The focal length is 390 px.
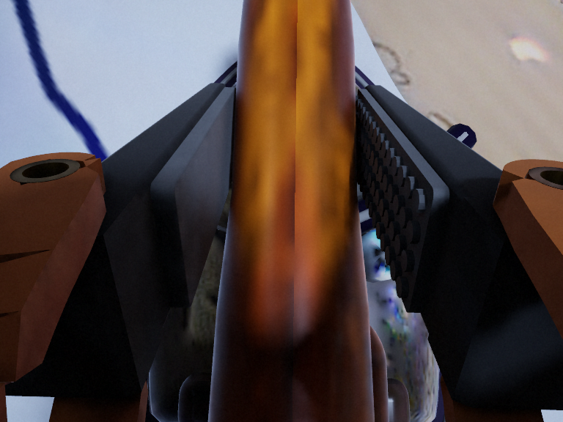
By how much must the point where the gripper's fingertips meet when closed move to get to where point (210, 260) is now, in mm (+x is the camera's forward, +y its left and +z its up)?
(48, 32, -43)

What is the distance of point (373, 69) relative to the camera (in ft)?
0.786

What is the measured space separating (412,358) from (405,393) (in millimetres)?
13

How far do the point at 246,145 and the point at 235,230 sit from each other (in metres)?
0.019

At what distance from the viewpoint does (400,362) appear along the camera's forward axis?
144 mm

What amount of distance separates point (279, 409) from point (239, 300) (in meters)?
0.019

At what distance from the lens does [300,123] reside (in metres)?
0.079

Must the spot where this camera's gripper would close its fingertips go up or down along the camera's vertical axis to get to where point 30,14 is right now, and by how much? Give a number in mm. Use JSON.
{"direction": "up", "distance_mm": 96}

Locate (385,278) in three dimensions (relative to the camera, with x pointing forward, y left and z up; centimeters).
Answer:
(13.3, -3.5, -2.3)

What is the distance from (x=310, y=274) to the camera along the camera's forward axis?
0.068 m

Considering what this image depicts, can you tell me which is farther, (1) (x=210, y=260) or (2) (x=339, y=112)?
(1) (x=210, y=260)

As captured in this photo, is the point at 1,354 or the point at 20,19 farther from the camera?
the point at 20,19

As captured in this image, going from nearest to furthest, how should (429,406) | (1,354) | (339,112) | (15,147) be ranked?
(1,354) < (339,112) < (429,406) < (15,147)

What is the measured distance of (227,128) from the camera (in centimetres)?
8.9

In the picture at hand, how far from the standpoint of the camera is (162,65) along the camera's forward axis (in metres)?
0.243

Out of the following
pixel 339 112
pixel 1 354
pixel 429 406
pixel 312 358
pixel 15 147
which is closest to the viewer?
pixel 1 354

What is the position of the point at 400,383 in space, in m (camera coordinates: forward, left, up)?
(0.141, -0.043, -0.062)

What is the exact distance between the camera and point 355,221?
7.9 centimetres

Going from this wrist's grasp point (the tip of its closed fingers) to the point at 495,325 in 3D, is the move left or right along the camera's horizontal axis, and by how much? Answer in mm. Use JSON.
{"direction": "right", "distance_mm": 18}

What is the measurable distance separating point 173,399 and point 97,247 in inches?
5.23

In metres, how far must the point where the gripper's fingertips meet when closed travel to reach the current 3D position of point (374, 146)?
0.032

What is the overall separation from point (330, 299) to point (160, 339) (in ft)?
0.095

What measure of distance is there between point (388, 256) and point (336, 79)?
1.67 inches

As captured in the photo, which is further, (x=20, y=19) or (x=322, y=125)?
(x=20, y=19)

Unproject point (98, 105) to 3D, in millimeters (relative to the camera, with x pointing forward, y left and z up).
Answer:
(232, 108, 63)

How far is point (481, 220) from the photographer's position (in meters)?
0.040

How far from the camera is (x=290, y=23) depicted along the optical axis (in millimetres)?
87
